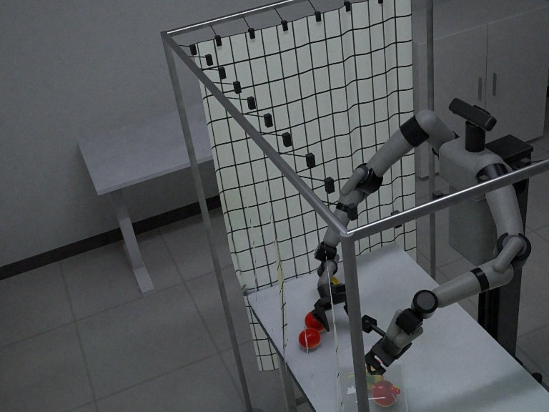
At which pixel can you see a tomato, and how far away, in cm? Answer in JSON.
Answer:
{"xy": [314, 335], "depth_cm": 228.6}

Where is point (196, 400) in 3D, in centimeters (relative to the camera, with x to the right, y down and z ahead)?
(-34.7, 86.0, 317.1)

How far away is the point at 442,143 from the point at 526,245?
0.532 metres

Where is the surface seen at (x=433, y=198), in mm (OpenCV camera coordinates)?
(294, -14, 1324)

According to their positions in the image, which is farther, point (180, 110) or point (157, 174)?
point (157, 174)

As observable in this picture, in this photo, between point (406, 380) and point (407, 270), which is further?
point (407, 270)

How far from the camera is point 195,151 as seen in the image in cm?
355.0

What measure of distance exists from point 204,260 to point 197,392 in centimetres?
96.8

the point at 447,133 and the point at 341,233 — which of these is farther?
the point at 447,133

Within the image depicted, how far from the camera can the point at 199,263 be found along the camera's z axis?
3995 millimetres

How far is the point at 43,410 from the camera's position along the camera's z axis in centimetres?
324.2

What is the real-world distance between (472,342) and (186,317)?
175.5 cm

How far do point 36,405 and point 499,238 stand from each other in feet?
7.627

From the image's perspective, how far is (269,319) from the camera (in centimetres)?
245.4

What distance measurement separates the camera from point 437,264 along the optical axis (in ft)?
12.202

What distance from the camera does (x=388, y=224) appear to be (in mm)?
1164

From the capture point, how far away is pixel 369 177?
91.68 inches

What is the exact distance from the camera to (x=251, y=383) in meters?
3.208
